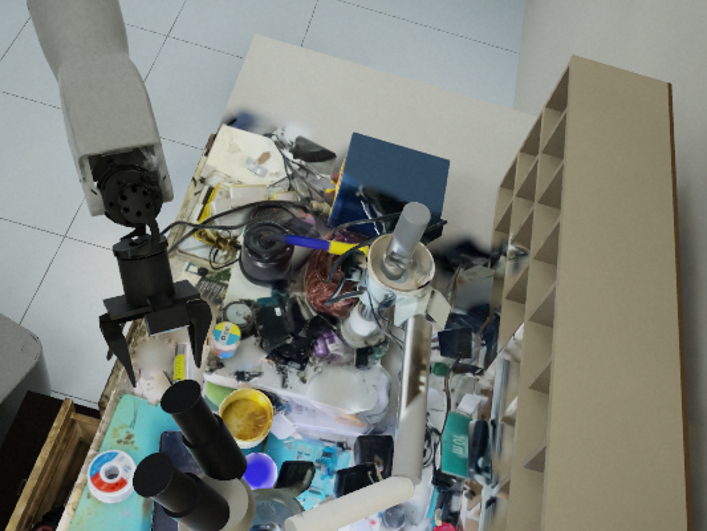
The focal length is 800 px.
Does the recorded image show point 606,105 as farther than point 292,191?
No

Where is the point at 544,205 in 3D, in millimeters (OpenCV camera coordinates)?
(256, -81, 1086)

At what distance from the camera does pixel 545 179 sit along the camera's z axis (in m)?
1.112

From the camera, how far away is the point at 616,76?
43.86 inches

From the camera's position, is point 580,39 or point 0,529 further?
point 580,39

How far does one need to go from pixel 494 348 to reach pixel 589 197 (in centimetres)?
28.3

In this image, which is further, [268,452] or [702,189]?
[702,189]

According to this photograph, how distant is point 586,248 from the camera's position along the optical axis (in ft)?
3.057

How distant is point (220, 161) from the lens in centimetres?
126.8

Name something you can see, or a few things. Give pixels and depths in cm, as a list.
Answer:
- solder wire spool (109, 475): 97.0 cm
- microscope (218, 481): 69.5 cm

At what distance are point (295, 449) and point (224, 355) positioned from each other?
153 mm

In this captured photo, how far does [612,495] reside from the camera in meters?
0.769

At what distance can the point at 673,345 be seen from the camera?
0.881m

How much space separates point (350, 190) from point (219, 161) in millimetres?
259

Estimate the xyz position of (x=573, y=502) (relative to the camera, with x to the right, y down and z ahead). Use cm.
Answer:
(20.6, 22.2, 75.7)

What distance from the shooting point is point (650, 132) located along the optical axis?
1065 millimetres

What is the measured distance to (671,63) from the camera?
137.8 centimetres

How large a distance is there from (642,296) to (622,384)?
121 millimetres
